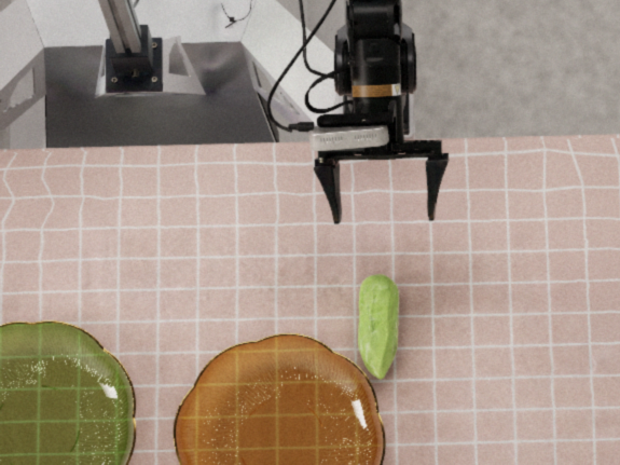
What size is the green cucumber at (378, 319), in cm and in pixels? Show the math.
Actual span: about 12.5 cm
Opposite edges: (376, 377), (380, 274)
Apparent span = sqrt((380 - 376)^2 + (377 - 274)^2) = 103 px
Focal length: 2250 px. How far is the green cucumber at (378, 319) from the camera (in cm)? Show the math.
Distance = focal length * actual span / apparent span = 2250 * 12.5 / 103 = 273.1 cm
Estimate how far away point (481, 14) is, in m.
3.630
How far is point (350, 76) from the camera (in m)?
2.647
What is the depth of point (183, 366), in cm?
271.1
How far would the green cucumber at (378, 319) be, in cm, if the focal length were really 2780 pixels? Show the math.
Distance = focal length * actual span / apparent span = 2780 * 12.5 / 103 = 337.4 cm
